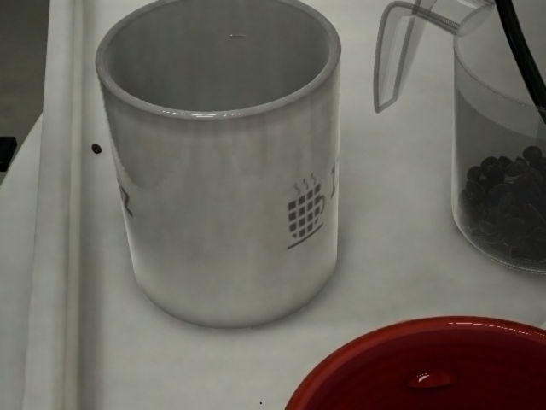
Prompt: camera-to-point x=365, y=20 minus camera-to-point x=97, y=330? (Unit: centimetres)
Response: 16.6

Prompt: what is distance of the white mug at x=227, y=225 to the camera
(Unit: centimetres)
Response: 30.3

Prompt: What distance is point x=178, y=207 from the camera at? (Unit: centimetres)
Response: 30.1

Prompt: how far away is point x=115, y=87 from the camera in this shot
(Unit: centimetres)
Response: 28.8

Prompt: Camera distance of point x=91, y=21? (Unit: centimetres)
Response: 50.9

